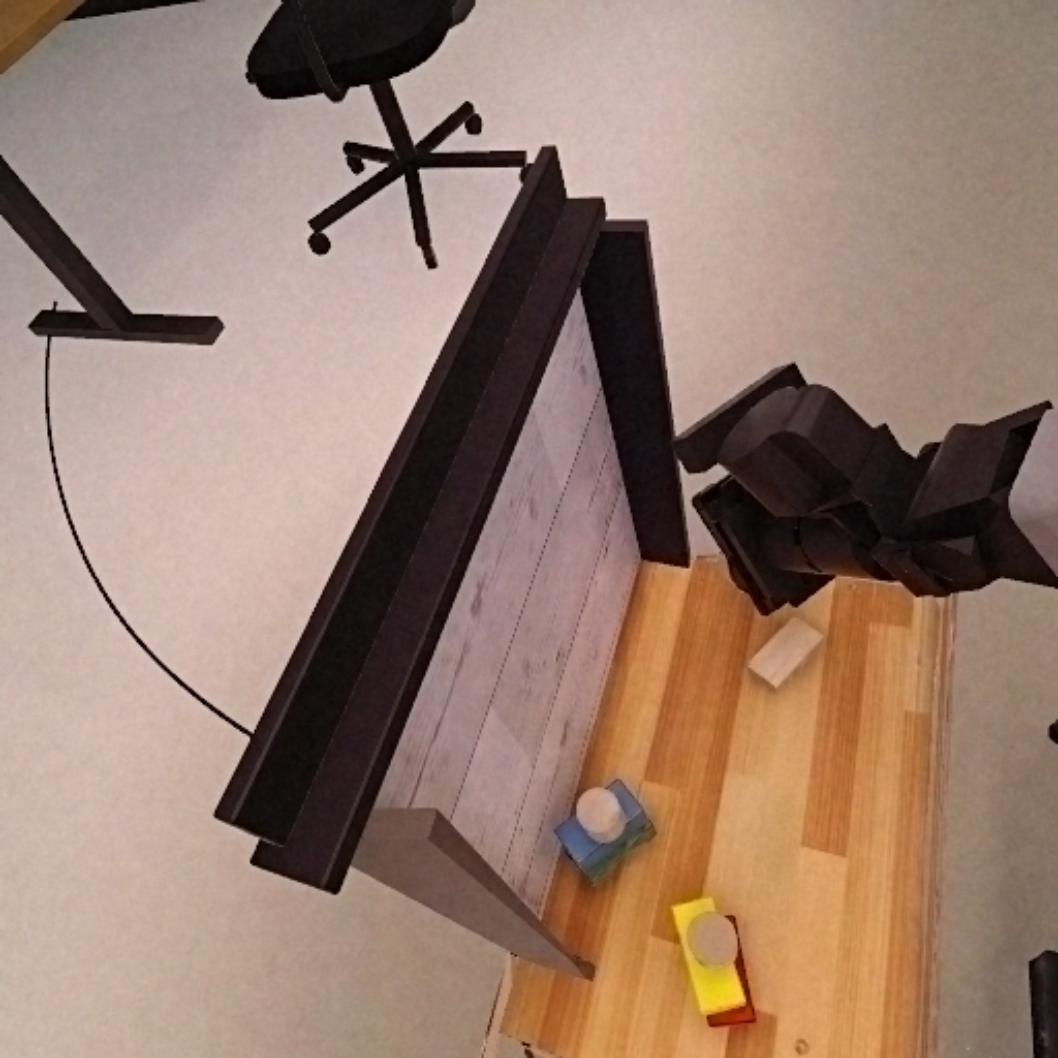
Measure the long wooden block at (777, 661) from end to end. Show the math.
True size ≈ 6.2 cm
Edges: (759, 681), (811, 626)
Size in the image = √((811 − 759)² + (681 − 626)²) = 76 px
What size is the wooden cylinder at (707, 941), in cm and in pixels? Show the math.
True size ≈ 2.8 cm
Edges: (688, 941), (737, 941)
Size in the image = 737 − 688 = 49 px
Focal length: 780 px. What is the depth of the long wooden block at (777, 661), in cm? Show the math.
Depth = focal length × true size ÷ size in the image = 780 × 6.2 ÷ 76 = 63.6 cm
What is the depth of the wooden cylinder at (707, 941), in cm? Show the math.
Depth = focal length × true size ÷ size in the image = 780 × 2.8 ÷ 49 = 44.6 cm
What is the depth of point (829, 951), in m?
0.51
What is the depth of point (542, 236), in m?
0.40
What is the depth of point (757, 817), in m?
0.57
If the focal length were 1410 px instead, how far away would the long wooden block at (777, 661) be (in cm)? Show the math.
Depth = focal length × true size ÷ size in the image = 1410 × 6.2 ÷ 76 = 115.0 cm
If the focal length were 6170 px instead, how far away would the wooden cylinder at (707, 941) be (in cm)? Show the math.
Depth = focal length × true size ÷ size in the image = 6170 × 2.8 ÷ 49 = 352.6 cm
